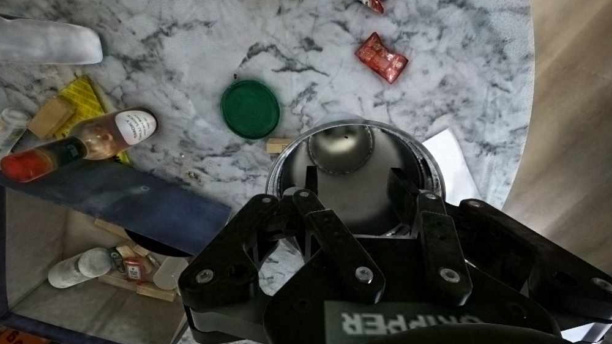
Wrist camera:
farthest of the sauce bottle at pixel x=145, y=123 and the white small bottle at pixel x=70, y=272 = The white small bottle.
measured depth of the green lid at pixel x=250, y=103 = 13.9 inches.
deeper object, the red sachet at pixel x=374, y=61 vs pixel x=272, y=240 = The red sachet at pixel x=374, y=61.
distance the sauce bottle at pixel x=145, y=123 to the white small bottle at pixel x=70, y=272 = 13.1 inches.
the red sachet at pixel x=374, y=61 to the green lid at pixel x=250, y=103 straight line = 7.0 inches.
pixel x=521, y=262 distance to camera = 4.0 inches.
pixel x=48, y=314 depth from viewpoint = 17.3 inches.
